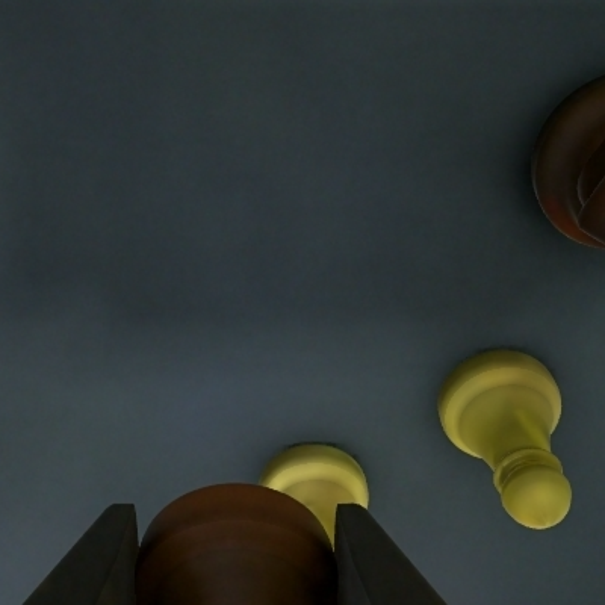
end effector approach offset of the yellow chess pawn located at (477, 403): 51mm
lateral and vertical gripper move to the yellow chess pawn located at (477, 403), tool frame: right 43mm, then down 14mm
